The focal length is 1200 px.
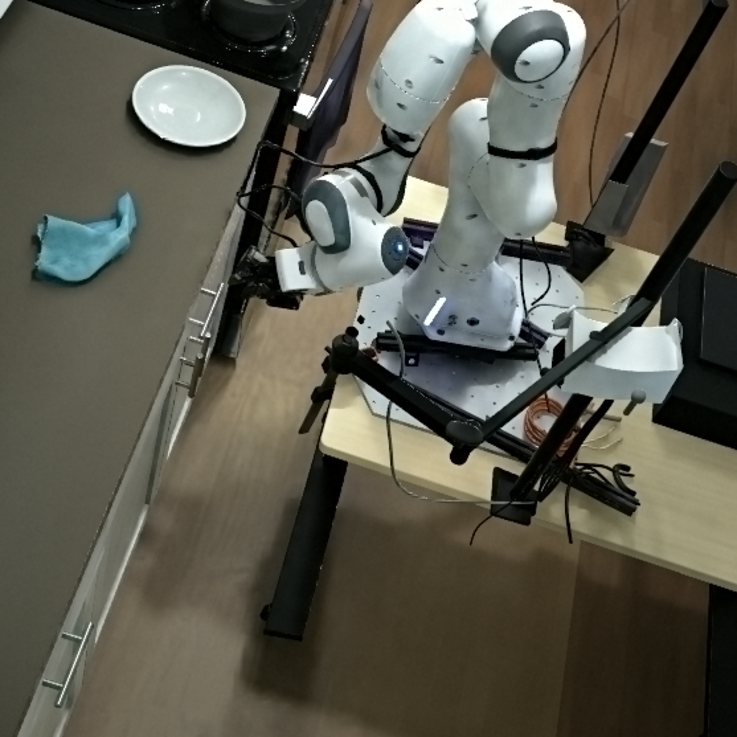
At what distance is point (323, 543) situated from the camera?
2678 mm

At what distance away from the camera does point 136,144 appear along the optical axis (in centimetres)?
212.4

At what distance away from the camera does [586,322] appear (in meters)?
1.57

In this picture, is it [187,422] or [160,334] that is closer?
[160,334]

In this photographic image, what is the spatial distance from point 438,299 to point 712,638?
125.3cm

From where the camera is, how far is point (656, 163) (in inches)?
90.52

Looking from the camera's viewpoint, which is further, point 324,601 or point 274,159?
point 324,601

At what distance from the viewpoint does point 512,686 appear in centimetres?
270.0

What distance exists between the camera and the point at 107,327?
1882 millimetres

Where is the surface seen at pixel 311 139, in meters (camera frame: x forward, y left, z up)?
(2.487, 0.116, 0.468)

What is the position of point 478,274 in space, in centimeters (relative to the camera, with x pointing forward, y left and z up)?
(203.5, -18.5, 15.8)

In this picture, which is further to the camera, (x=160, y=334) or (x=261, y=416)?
(x=261, y=416)

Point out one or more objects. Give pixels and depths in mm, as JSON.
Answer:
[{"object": "white plate", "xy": [185, 115], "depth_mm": 2189}, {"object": "blue towel", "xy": [65, 252], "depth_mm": 1930}]

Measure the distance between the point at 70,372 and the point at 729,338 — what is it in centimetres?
118.3

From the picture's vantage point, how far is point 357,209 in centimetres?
179.5

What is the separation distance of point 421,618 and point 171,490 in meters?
0.65

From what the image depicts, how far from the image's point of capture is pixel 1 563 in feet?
5.30

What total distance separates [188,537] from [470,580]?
0.67m
